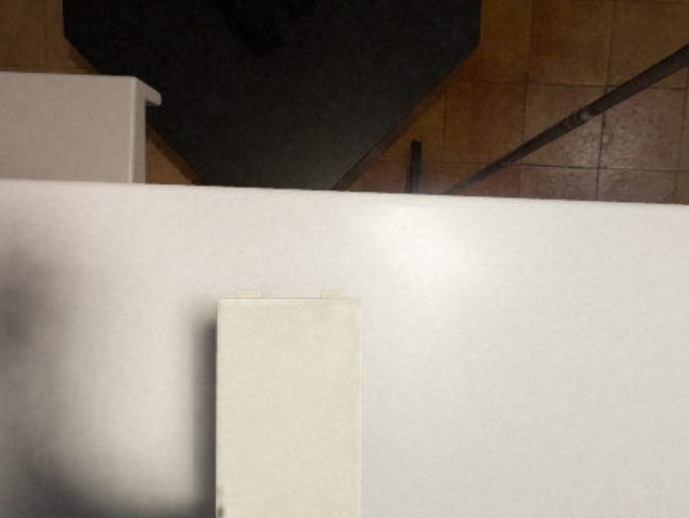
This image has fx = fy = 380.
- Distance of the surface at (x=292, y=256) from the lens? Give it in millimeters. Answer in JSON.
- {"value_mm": 133}
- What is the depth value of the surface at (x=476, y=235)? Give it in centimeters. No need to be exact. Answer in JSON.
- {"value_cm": 14}
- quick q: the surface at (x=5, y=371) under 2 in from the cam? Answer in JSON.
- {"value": false}
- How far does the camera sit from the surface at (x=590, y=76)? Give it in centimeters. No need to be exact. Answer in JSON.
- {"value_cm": 100}
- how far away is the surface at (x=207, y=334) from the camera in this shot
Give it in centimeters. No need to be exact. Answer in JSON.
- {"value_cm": 13}
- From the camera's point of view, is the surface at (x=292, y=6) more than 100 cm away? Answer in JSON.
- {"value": false}
